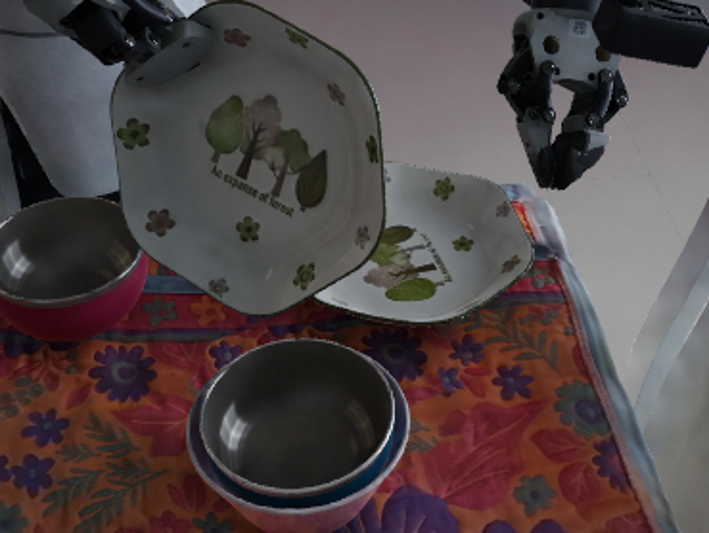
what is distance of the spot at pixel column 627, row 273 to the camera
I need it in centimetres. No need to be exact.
Estimated at 207 cm.

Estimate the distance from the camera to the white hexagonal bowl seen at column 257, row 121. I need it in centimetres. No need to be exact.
75 cm.

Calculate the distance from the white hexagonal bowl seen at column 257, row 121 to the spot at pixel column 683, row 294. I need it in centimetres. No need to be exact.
Close to 40 cm.

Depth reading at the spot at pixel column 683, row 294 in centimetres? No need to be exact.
I'd estimate 94 cm.

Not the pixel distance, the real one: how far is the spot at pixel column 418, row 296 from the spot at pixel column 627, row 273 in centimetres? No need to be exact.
123 cm

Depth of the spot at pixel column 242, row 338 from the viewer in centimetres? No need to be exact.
It's about 89 cm away.

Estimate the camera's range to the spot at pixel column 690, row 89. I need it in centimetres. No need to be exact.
250 cm.

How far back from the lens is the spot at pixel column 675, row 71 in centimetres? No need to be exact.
It's about 256 cm away.

